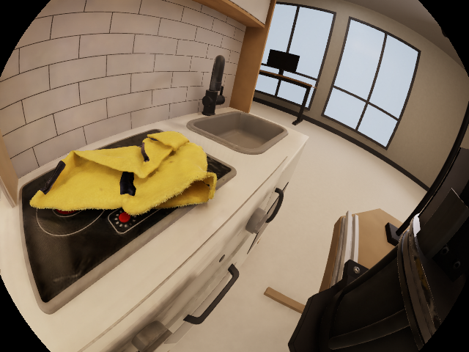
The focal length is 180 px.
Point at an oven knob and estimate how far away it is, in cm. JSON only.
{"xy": [250, 227], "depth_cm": 22.0}
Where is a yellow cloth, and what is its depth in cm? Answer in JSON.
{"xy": [162, 169], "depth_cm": 17.9}
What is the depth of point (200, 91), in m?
0.414
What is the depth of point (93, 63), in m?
0.168
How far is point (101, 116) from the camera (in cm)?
23.0
